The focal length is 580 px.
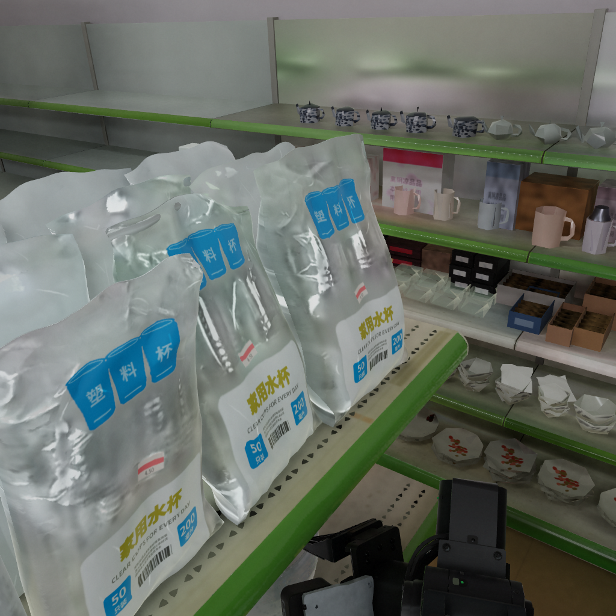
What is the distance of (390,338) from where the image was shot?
2.051 ft

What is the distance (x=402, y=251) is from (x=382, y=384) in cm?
167.0

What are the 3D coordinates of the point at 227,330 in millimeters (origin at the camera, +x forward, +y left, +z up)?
(463, 64, -18)

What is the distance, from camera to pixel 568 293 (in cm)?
189.7

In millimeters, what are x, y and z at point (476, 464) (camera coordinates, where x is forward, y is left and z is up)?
(2165, -625, -578)

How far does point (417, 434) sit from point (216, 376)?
6.404ft

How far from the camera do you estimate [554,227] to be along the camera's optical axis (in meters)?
1.639

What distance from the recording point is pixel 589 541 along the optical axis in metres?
1.846

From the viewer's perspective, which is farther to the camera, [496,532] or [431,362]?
[431,362]

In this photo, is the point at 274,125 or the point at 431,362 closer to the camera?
the point at 431,362

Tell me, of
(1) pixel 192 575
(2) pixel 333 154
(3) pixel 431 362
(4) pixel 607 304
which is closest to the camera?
(1) pixel 192 575

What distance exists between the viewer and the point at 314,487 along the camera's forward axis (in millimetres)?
523

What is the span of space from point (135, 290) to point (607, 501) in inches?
80.39

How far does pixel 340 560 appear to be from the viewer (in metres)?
0.785

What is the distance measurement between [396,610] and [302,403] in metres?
0.187

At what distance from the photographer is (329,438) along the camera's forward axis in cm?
58.1

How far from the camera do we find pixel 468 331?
6.117ft
